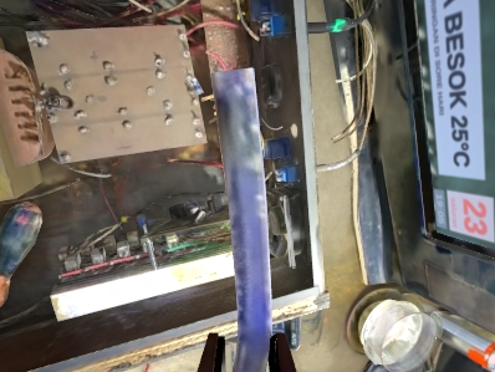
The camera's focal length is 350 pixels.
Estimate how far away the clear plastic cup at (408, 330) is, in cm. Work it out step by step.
Real size ≈ 10.0 cm
Opposite edges: (380, 360), (425, 314)
Apparent size = sqrt((425 - 380)^2 + (360 - 314)^2) = 64 px
Depth = focal length * real size / apparent size = 350 * 10.0 / 64 = 54.7 cm
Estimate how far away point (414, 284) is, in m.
0.508
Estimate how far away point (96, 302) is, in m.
0.310
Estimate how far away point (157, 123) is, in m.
0.304
